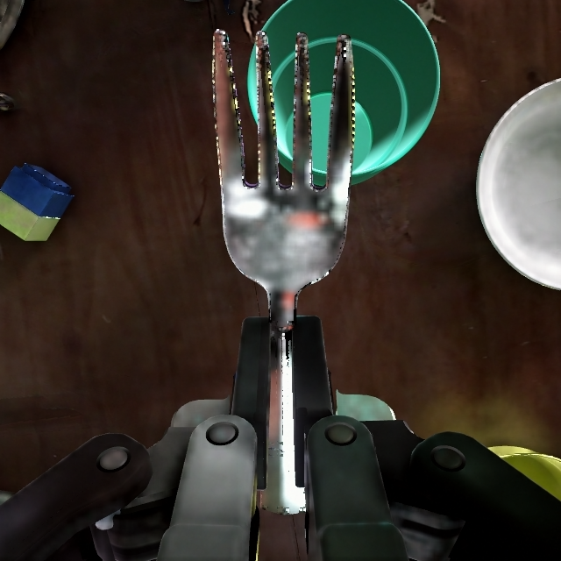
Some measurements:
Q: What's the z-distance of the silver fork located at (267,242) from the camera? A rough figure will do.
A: 13 cm.
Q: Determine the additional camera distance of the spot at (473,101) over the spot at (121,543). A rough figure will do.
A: 29 cm.
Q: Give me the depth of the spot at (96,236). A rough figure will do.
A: 40 cm.
